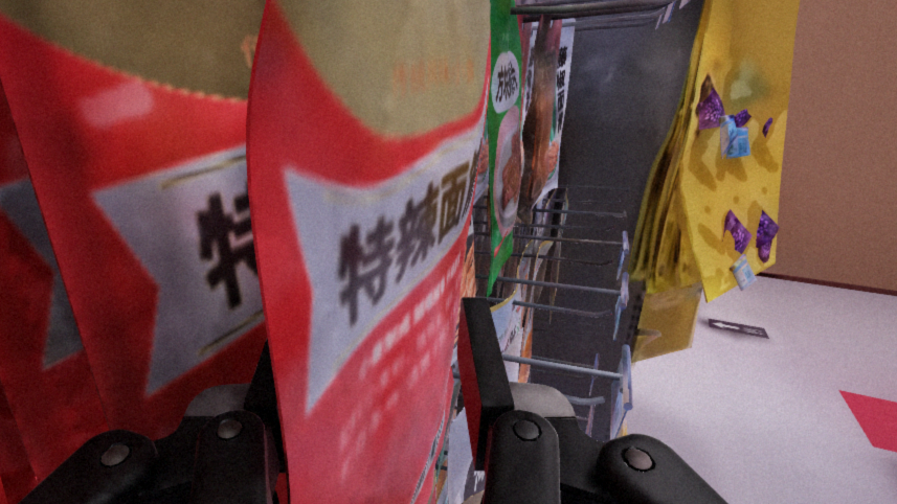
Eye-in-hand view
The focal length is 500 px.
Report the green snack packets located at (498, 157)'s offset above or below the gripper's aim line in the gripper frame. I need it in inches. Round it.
down 2 inches
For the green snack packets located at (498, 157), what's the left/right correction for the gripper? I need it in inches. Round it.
right 4 inches
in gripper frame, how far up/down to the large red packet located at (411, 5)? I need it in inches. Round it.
up 3 inches
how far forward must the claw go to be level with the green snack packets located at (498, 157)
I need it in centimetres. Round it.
around 31 centimetres
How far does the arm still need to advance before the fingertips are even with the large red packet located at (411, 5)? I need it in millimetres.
around 16 millimetres
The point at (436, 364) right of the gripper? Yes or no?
yes
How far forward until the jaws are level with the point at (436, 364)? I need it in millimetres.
around 28 millimetres
